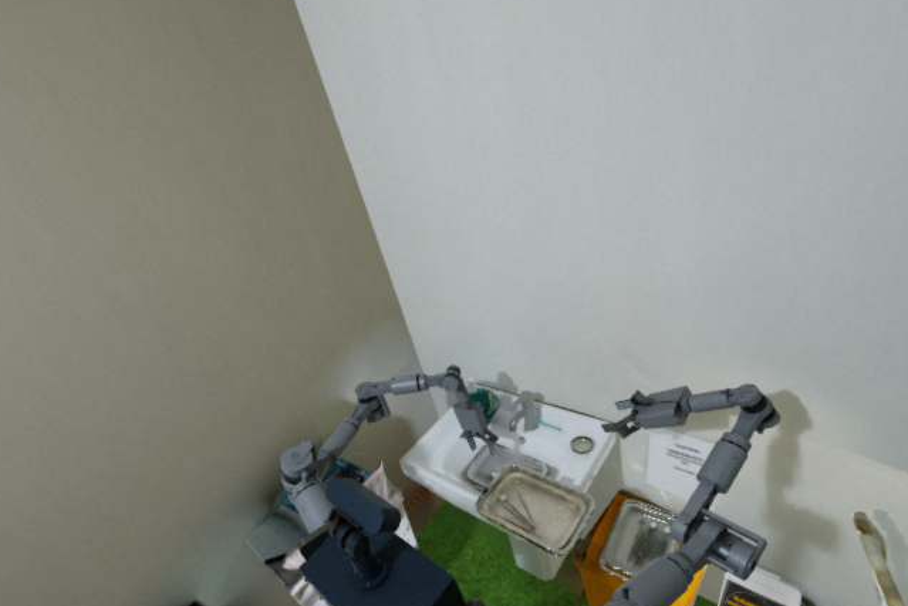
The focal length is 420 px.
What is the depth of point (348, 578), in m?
0.77
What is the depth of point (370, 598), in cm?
72.8
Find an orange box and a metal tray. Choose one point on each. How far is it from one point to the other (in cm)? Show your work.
Orange box: at (584, 555), depth: about 142.8 cm
Metal tray: at (550, 509), depth: about 119.4 cm
Offset across the image: about 28.9 cm
Depth offset = 142.8 - 119.4 = 23.4 cm
Distance = sqrt(offset across the image^2 + depth offset^2) = sqrt(28.9^2 + 23.4^2) = 37.2 cm
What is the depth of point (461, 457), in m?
1.62
